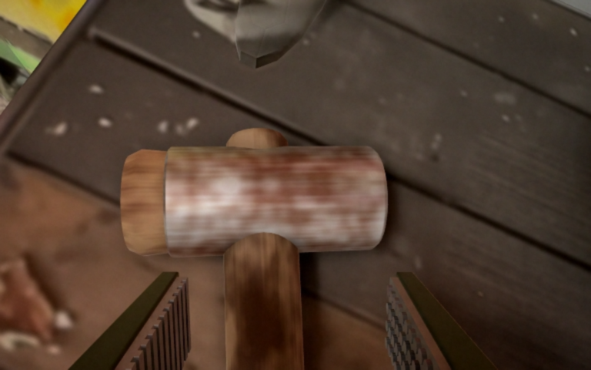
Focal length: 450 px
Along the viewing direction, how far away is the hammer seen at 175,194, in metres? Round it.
0.17m.

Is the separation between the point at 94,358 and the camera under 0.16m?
Yes.

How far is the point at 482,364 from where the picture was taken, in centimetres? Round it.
8cm.

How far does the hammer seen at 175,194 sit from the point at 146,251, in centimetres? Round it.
3cm.

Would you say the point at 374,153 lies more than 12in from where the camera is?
No.

